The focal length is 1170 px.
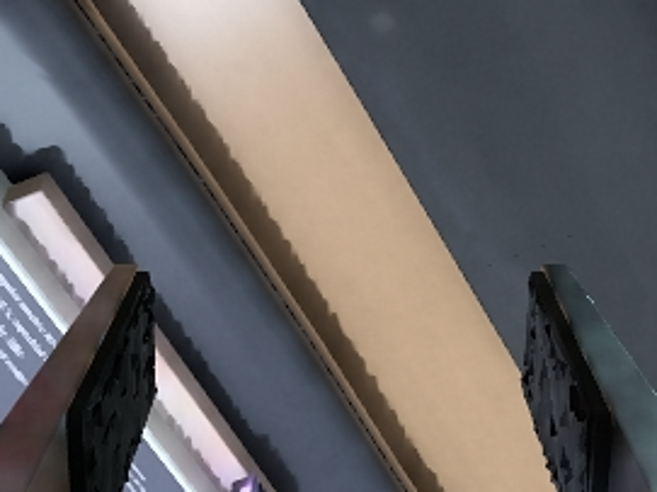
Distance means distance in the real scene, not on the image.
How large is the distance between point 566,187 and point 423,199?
0.034 meters

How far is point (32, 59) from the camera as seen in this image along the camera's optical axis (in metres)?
0.235

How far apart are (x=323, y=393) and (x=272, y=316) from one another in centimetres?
2.9

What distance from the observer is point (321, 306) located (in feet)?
1.008

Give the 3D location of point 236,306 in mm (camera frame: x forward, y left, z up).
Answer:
(278, 22, -14)

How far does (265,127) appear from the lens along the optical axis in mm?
272

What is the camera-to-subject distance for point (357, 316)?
1.014 ft

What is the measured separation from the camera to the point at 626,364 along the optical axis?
153mm

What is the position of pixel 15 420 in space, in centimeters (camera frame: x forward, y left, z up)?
(13.9, 3.7, -2.0)

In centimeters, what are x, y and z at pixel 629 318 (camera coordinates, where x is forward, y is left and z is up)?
(30.4, -7.8, -1.9)

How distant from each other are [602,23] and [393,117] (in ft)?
0.165

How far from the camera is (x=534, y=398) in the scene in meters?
0.184

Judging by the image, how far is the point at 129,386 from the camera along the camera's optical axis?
0.171m

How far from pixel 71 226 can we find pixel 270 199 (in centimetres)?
5.5

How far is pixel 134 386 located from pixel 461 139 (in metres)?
0.120

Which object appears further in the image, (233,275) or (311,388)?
(311,388)

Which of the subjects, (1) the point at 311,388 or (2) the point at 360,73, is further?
(1) the point at 311,388

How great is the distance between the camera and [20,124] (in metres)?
0.243

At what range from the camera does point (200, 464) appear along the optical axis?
0.293 meters

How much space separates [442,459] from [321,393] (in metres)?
0.062
